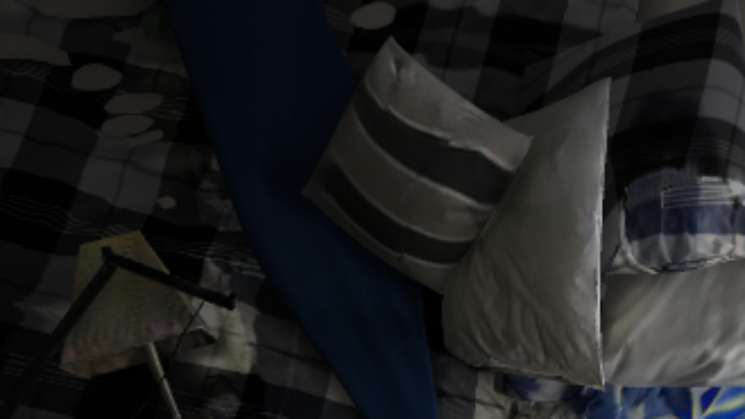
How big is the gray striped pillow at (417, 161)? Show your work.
Real size ≈ 37.1 cm
Opposite edges: (363, 244), (461, 95)
Size in pixels = sqrt((461 - 363)^2 + (244 - 95)^2) = 178 px
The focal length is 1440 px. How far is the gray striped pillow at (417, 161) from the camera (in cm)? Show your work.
Distance from the camera = focal length * real size / size in pixels = 1440 * 37.1 / 178 = 300.1 cm
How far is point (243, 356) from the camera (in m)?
3.00
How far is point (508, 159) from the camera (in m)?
2.82
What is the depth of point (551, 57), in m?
3.13
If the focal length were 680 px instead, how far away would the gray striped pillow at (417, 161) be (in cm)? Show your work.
Distance from the camera = focal length * real size / size in pixels = 680 * 37.1 / 178 = 141.7 cm
